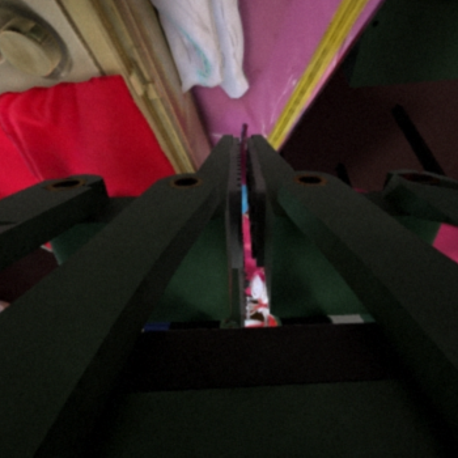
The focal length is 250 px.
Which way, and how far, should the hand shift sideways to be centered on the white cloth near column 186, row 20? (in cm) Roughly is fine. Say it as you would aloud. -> Left: four centimetres.
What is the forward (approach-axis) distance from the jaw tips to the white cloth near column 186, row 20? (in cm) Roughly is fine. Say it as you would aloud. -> Ten centimetres.
